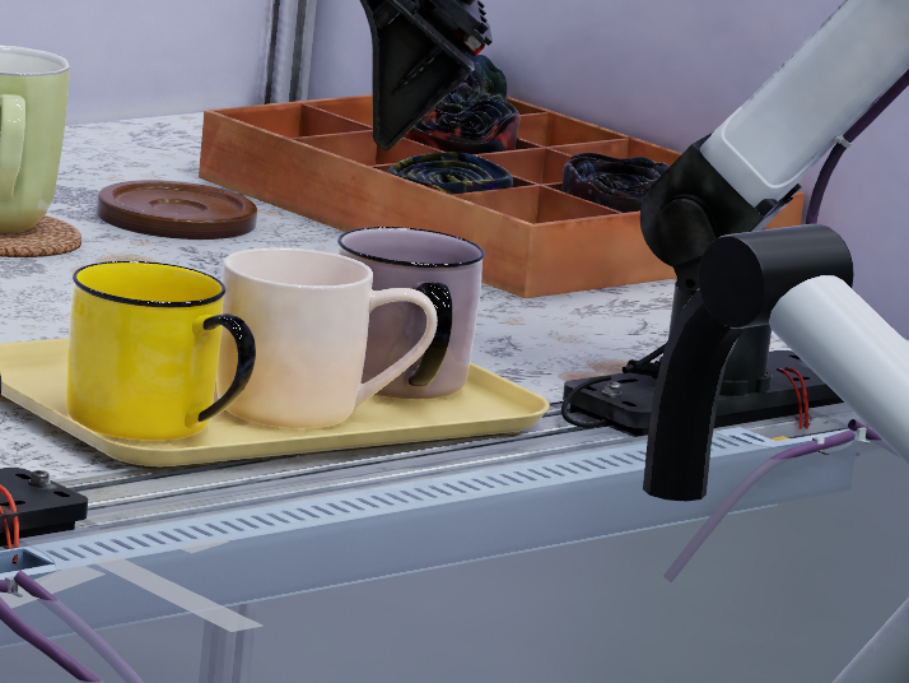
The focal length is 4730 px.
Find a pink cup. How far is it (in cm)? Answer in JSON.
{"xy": [318, 334], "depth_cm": 275.3}
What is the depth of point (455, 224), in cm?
317.8
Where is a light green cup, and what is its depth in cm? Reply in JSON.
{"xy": [4, 163], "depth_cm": 309.4}
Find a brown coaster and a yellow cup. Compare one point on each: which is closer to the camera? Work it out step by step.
Brown coaster: pixel (189, 219), depth ≈ 321.0 cm
Yellow cup: pixel (167, 354), depth ≈ 270.7 cm
Comparison: 270.7 < 321.0
Closer: yellow cup
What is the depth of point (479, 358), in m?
2.982
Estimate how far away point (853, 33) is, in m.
2.816
